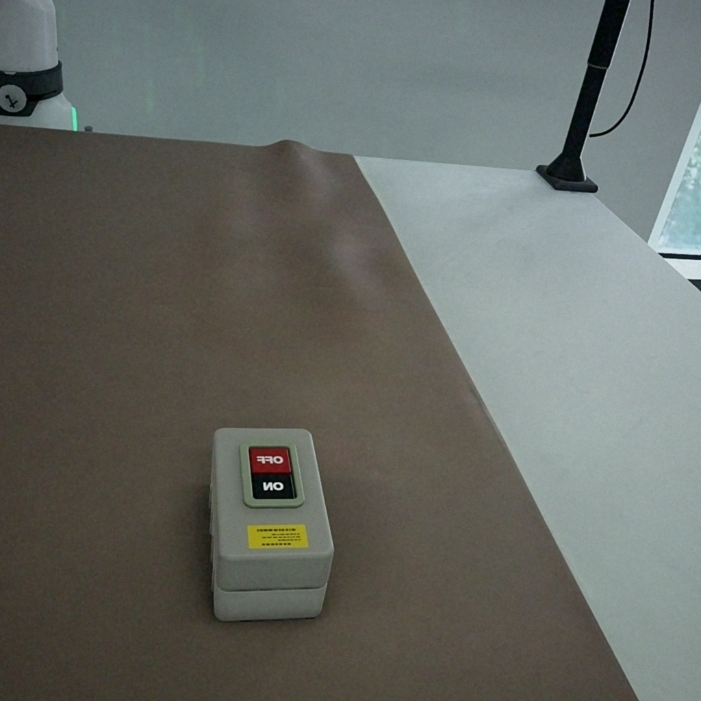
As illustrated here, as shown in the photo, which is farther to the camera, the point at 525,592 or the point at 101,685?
the point at 525,592

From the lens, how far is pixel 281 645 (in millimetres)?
392

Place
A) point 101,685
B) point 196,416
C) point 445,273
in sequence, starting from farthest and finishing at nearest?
point 445,273 > point 196,416 > point 101,685

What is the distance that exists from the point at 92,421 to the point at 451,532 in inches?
9.33

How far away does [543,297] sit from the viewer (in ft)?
2.511

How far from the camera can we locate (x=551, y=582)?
0.453 m

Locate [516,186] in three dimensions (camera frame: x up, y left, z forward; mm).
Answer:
(211, -213, 1026)

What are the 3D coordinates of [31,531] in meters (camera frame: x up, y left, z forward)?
(-0.097, 0.171, 0.429)

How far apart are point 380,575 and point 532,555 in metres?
0.096

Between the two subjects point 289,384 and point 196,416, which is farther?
point 289,384

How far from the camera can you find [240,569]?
0.378 metres

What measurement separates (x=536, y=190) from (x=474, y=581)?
2.260 feet

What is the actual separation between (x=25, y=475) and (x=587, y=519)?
13.52 inches

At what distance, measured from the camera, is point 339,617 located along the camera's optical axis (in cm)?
41.1

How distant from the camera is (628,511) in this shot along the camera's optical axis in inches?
20.43

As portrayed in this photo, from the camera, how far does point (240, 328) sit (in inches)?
24.96

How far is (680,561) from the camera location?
48.6 cm
